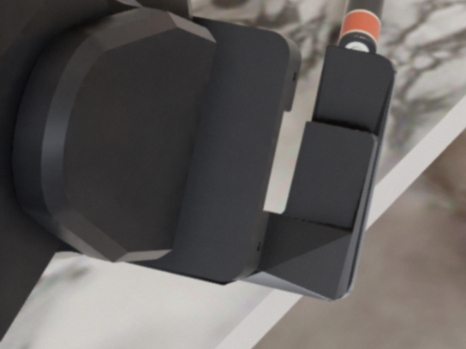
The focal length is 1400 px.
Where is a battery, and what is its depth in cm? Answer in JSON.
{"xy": [358, 14], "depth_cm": 50.6}
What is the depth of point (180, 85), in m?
0.321
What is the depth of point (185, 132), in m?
0.331
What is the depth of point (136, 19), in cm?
29.8
